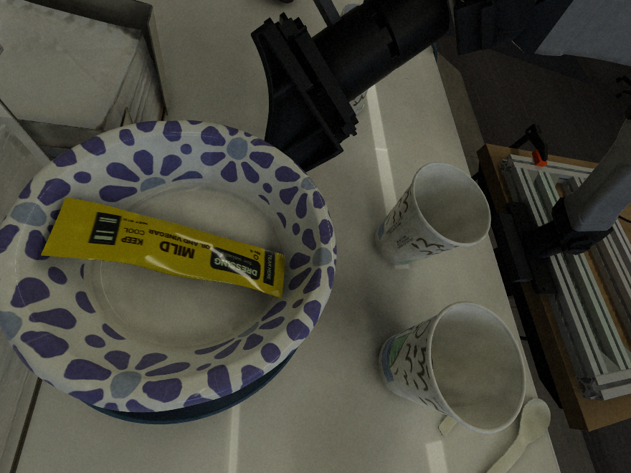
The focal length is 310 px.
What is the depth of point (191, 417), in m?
0.192
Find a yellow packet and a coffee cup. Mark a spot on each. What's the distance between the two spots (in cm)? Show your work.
Yellow packet: pixel (74, 228), depth ≈ 14.1 cm
Coffee cup: pixel (479, 359), depth ≈ 27.7 cm
Gap in the image plane ≈ 27.0 cm
Depth gap = 27.7 - 14.1 = 13.6 cm
Straight-line distance = √(gap in the image plane² + depth gap²) = √(27.0² + 13.6²) = 30.2 cm
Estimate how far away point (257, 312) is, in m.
0.181
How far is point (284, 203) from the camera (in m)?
0.201
